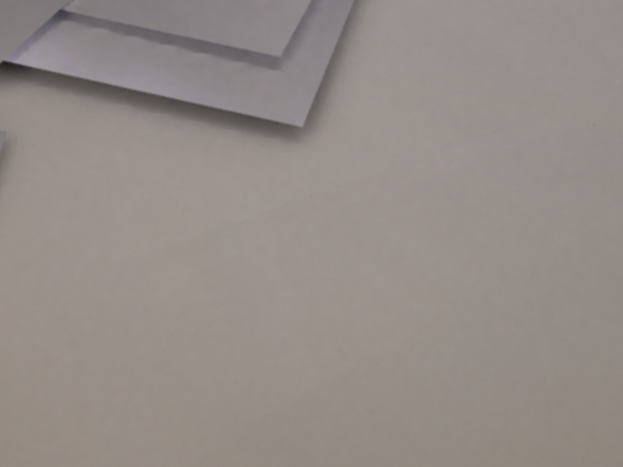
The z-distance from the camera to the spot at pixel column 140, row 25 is 317 mm.
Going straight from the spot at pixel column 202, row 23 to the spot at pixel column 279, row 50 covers 20 mm.
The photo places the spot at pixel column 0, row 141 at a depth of 303 mm.
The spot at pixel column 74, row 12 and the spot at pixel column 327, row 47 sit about 59 mm from each other.
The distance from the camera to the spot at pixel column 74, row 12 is 320 mm.
